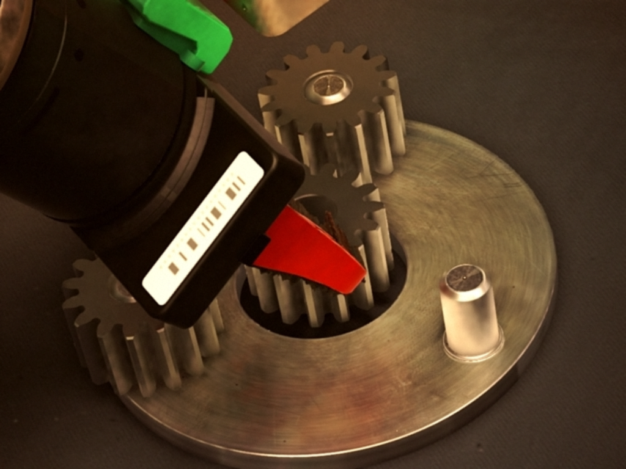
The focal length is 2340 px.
The camera's distance to the spot at pixel (154, 274) comes out to 576 mm.
The spot at pixel (380, 316) is at a depth of 667 mm.
The camera is separated from the spot at pixel (36, 430) by 666 mm.
The z-distance from the camera to the spot at pixel (326, 21) is 776 mm.
The real-world distance between the spot at pixel (326, 21) and the spot at pixel (498, 248) is approximately 132 mm.
The camera sees the spot at pixel (593, 291) at a depth of 673 mm.
The distance between the lens and the spot at pixel (498, 248) is 679 mm.
Along the camera's viewing axis, the spot at pixel (299, 41) is 771 mm out.
